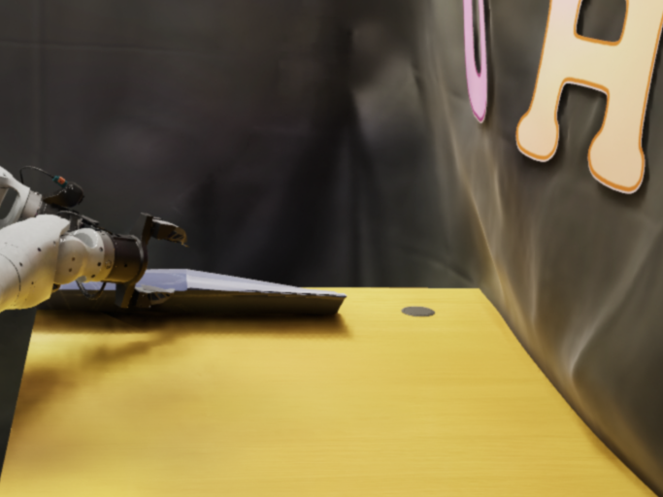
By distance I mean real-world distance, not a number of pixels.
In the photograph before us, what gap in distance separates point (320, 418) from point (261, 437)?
109 millimetres

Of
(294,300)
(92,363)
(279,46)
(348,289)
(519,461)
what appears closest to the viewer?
(519,461)

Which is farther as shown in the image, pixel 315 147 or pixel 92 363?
pixel 315 147

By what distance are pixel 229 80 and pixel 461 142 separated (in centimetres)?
55.9

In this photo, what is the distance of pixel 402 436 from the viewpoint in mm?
1850

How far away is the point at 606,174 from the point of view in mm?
1818

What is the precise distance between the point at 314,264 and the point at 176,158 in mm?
368

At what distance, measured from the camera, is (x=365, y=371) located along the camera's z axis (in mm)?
2098

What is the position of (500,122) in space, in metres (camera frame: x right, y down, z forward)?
(0.257, -0.191, 2.132)

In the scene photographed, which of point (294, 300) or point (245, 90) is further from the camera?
point (245, 90)

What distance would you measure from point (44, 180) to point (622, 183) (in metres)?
1.375

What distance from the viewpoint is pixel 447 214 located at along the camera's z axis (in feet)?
8.824

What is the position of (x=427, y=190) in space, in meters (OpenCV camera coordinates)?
(0.191, -0.114, 2.770)

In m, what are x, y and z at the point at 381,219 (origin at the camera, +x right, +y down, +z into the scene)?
(0.101, -0.059, 2.854)

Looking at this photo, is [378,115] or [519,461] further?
[378,115]

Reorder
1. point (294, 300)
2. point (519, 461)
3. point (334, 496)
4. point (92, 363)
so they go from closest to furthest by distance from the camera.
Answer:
point (334, 496)
point (519, 461)
point (92, 363)
point (294, 300)

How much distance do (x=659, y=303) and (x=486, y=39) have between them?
0.648 meters

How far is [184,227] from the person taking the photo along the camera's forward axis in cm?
283.7

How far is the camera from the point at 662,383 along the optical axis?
1.623 meters

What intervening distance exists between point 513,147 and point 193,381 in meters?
0.590

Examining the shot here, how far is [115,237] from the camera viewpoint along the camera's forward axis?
82.08 inches

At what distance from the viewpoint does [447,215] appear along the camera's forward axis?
2.691 meters

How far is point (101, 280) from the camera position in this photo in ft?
6.805
